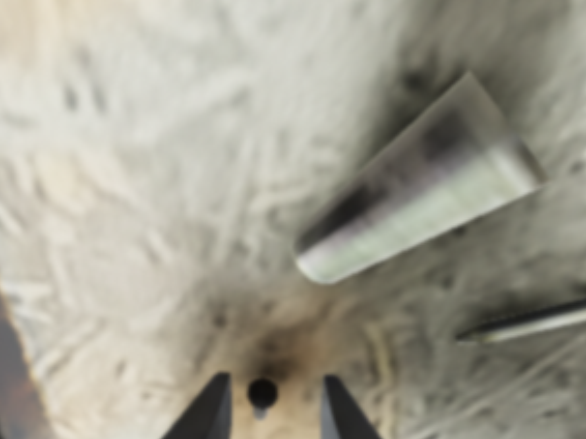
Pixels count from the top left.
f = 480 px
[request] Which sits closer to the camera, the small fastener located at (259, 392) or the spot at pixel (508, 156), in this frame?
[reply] the spot at pixel (508, 156)
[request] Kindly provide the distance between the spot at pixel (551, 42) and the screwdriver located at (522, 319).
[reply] around 5.3 cm
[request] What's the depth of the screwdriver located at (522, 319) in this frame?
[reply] around 9.9 cm
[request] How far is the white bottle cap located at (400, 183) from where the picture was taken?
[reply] around 7.2 cm
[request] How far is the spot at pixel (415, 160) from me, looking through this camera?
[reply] around 7.0 cm
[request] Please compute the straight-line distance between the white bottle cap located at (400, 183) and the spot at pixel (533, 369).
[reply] around 6.8 cm
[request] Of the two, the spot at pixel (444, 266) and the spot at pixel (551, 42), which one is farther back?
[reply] the spot at pixel (444, 266)
